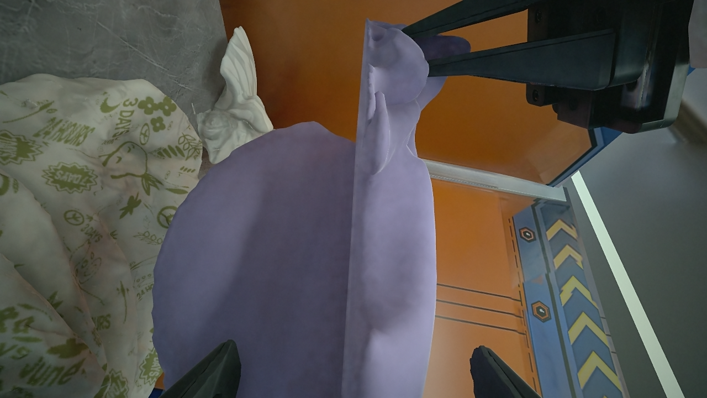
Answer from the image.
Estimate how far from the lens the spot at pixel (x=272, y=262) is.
156 millimetres

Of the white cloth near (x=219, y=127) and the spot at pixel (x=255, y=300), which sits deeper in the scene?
The white cloth near (x=219, y=127)

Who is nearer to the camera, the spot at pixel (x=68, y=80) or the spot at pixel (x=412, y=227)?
The spot at pixel (x=412, y=227)

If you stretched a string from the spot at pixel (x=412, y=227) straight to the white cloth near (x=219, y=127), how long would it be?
522 millimetres

